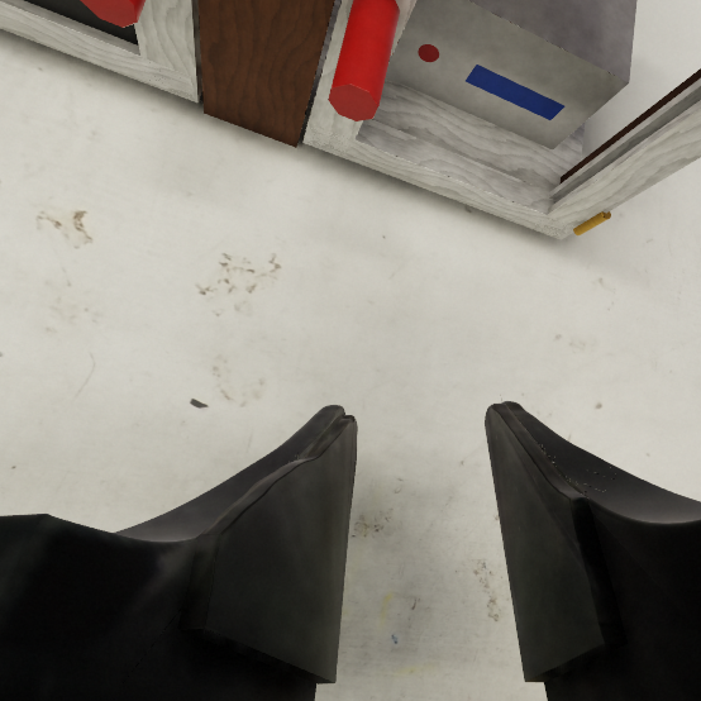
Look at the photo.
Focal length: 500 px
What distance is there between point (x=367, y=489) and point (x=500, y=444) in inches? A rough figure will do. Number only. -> 5
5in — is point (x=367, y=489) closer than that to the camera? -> No
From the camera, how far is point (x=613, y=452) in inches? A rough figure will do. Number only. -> 10
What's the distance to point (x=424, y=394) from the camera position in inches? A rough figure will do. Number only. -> 10
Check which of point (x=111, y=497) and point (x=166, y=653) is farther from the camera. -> point (x=111, y=497)
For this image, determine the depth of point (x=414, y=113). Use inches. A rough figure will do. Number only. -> 10
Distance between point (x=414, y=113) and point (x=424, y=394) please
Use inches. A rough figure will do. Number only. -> 6
